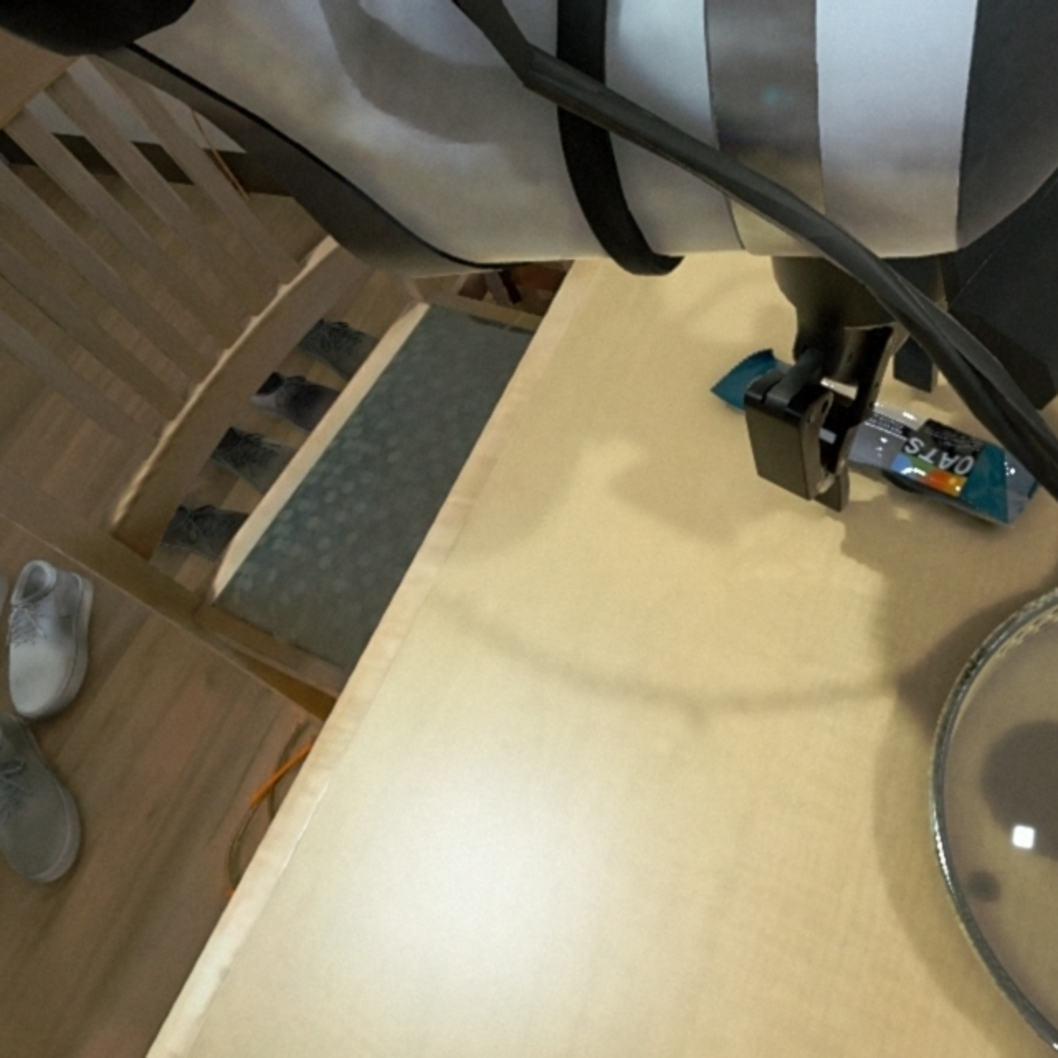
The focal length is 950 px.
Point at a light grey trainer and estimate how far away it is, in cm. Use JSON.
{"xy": [40, 642], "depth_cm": 144.7}
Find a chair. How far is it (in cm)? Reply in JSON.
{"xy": [351, 505], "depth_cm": 91.7}
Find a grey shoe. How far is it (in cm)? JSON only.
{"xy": [48, 845], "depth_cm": 130.7}
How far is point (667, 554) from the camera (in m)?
0.478
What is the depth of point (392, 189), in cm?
19.7
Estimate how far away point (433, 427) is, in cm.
94.1
